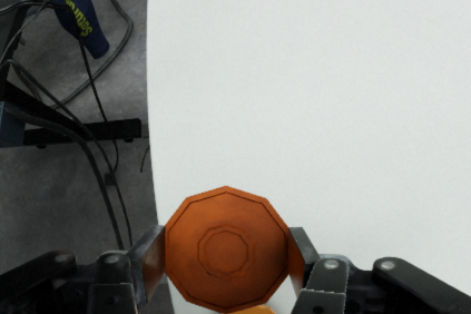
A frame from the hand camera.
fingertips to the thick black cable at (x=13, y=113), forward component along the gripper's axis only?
It's 151 millimeters.

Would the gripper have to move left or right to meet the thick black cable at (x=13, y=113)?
Left, that's it.

